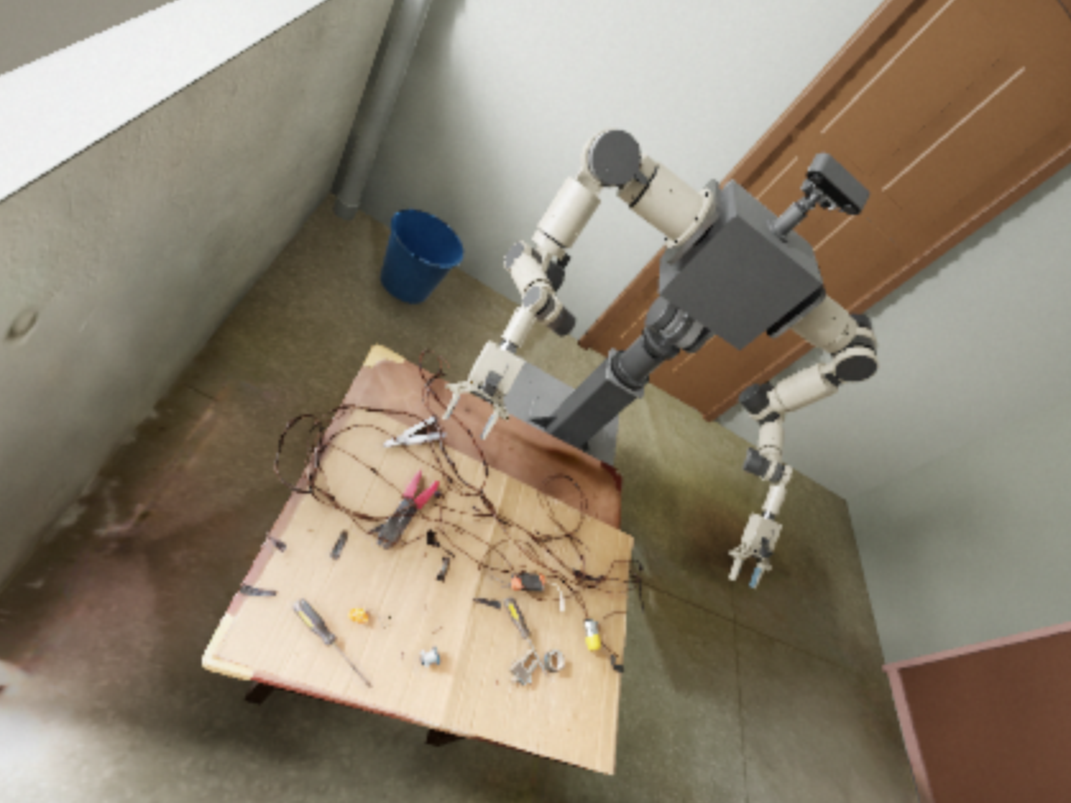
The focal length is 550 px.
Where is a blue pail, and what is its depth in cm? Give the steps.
Pixel: (433, 241)
Edge pixels: (413, 304), (431, 214)
Apparent size = √((431 - 413)² + (304 - 214)²) = 92 px
Actual size ≈ 36.6 cm
Distance = focal length · actual size / apparent size = 550 · 36.6 / 92 = 218.8 cm
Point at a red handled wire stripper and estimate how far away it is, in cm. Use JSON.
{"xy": [397, 522], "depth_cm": 106.8}
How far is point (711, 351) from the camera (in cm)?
277.0
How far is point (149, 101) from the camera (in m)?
0.85
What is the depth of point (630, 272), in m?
2.50
